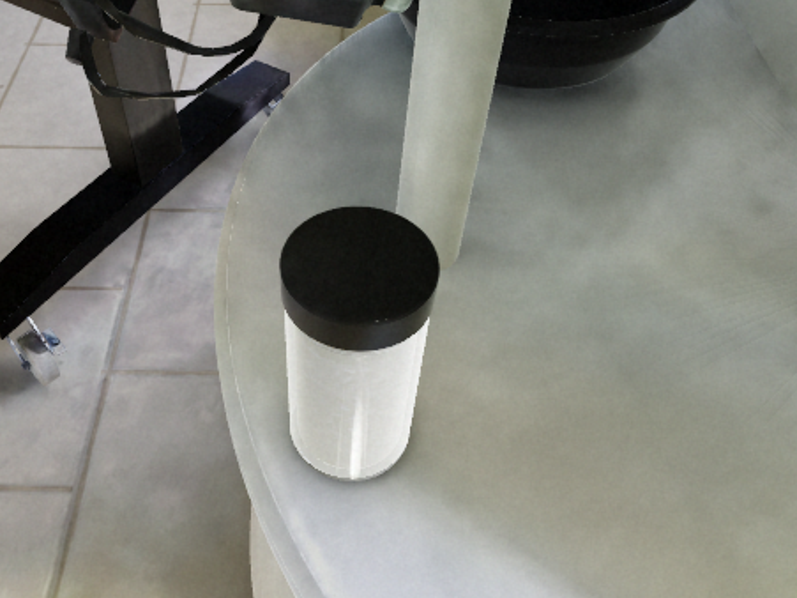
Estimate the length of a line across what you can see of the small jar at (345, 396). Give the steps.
Real size ≈ 4.0 cm
Endpoints: (288, 393), (415, 401)
Size in the image = √((415 − 288)² + (401 − 393)²) = 127 px
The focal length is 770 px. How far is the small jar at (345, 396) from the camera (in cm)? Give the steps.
Distance = focal length × real size ÷ size in the image = 770 × 4.0 ÷ 127 = 24.3 cm
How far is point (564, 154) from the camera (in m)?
0.382
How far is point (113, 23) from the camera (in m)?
0.396
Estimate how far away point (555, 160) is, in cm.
37.9
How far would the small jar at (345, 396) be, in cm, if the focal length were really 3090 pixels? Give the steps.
Distance = focal length × real size ÷ size in the image = 3090 × 4.0 ÷ 127 = 97.3 cm
